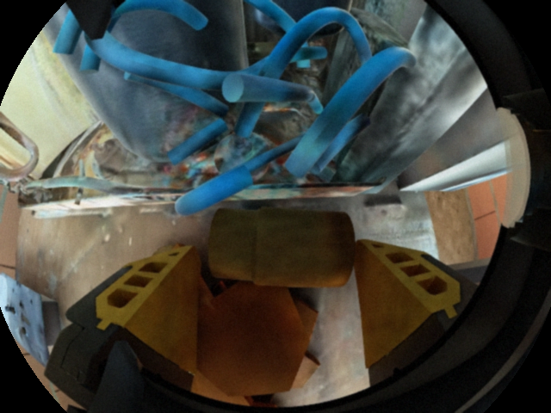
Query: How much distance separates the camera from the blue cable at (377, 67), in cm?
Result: 3.3 cm
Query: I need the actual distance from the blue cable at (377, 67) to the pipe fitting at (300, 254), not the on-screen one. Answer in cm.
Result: 7.4 cm
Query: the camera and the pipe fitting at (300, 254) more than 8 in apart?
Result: no
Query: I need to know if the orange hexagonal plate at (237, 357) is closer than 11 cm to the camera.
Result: yes
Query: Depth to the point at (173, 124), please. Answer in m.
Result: 0.090 m
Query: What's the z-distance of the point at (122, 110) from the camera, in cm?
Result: 7.1 cm
